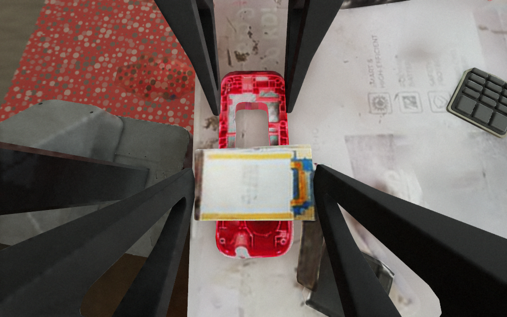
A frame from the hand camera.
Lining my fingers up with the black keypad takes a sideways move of 163 millimetres right.
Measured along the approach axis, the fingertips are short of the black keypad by 62 millimetres.
